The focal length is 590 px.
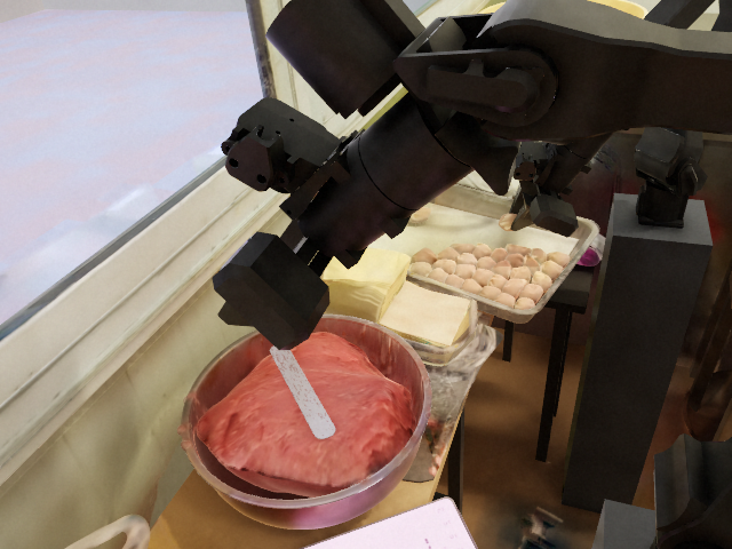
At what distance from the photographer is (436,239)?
94.4 cm

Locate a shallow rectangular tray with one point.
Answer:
(587, 235)

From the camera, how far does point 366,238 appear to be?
0.366 meters

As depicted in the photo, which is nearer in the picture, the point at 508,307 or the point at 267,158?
the point at 267,158

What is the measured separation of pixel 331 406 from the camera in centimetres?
55.1

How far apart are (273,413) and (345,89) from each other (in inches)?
13.55

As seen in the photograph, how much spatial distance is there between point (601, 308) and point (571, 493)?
1.754ft

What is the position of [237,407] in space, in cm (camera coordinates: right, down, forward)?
(-12.4, 12.9, 57.1)

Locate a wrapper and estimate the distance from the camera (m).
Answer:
(426, 312), 0.748 m

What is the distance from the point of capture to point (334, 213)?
35.3 cm

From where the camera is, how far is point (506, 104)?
266 millimetres

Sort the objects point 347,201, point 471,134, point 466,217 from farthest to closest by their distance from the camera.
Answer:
point 466,217 > point 347,201 > point 471,134

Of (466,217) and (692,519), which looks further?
(466,217)

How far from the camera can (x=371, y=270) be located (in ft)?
2.457

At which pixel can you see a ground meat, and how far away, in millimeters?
[245, 426], 556 millimeters

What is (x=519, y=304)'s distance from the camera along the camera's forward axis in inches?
30.26

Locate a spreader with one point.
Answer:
(309, 396)

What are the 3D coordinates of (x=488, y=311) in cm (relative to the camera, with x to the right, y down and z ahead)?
(16.4, 5.0, 78.7)

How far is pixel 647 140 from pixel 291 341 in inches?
29.64

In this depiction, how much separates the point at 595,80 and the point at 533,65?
2.8 cm

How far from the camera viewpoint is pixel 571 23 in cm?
25.9

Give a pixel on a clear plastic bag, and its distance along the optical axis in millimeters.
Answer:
(468,344), 727 millimeters
